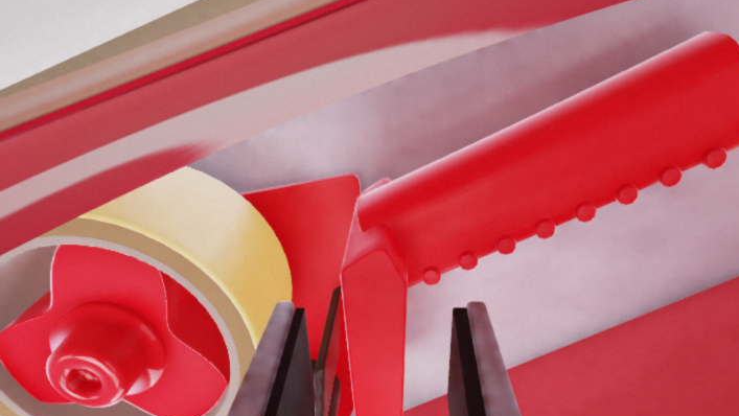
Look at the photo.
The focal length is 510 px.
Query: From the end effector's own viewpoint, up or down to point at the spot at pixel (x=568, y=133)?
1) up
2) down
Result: 1
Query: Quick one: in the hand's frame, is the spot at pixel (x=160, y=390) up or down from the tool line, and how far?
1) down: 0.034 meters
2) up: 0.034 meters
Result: 1
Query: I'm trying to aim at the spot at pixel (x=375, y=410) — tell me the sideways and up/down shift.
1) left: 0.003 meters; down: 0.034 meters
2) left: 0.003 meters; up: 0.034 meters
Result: 1
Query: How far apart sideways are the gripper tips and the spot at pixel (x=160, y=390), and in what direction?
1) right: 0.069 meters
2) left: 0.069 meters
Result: 2
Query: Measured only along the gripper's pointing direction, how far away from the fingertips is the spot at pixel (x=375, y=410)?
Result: 0.013 meters.
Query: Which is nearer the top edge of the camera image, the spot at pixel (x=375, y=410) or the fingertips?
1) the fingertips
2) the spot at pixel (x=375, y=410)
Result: 1
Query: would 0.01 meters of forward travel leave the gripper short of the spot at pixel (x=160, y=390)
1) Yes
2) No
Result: 1
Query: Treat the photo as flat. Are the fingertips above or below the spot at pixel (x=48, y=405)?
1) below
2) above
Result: 2
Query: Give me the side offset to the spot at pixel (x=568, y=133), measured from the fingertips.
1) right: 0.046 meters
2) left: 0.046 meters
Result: 1
